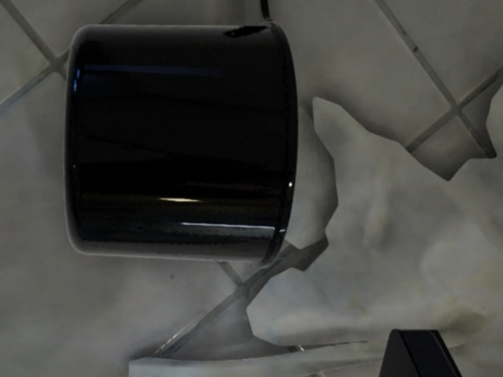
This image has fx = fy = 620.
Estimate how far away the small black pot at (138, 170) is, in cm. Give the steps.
True size: about 6.1 cm
Edges: (64, 94), (297, 94)
Size in pixels = 297 - 64 = 233 px
Depth = focal length * true size / size in pixels = 620 * 6.1 / 233 = 16.2 cm
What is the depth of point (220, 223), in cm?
16.8
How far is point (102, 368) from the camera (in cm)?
23.7
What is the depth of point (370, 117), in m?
0.243
